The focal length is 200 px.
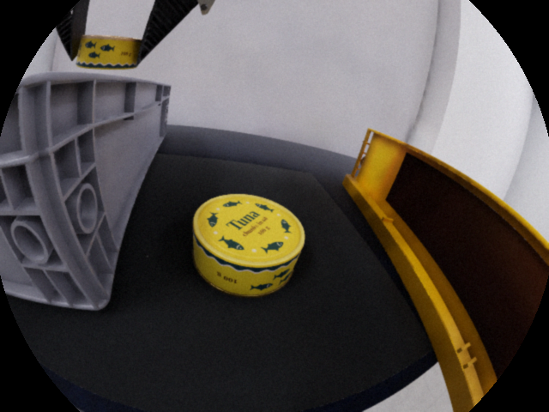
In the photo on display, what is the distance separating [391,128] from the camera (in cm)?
64.2

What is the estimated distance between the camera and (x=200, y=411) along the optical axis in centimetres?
4.5

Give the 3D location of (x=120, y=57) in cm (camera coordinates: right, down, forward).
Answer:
(-13.3, -12.9, 9.5)

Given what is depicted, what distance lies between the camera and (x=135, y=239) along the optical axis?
0.388 feet

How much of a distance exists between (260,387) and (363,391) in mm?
57

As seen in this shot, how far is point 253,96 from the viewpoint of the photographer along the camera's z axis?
51.6 centimetres

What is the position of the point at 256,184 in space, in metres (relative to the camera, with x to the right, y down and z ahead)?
(-0.023, -0.026, 0.242)

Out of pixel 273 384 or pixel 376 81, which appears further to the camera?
pixel 376 81

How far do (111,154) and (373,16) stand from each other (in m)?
0.832

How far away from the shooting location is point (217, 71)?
454mm

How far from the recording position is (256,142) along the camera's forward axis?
457 millimetres

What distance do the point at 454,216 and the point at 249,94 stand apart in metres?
0.569

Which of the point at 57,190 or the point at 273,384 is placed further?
the point at 273,384

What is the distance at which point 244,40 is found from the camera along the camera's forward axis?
1.359 ft

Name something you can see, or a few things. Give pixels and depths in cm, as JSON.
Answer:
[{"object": "round yellow can", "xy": [238, 263], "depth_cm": 9.1}]

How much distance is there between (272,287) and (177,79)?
60.3cm

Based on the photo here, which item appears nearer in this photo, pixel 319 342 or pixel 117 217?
pixel 319 342

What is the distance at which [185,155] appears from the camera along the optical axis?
0.282m
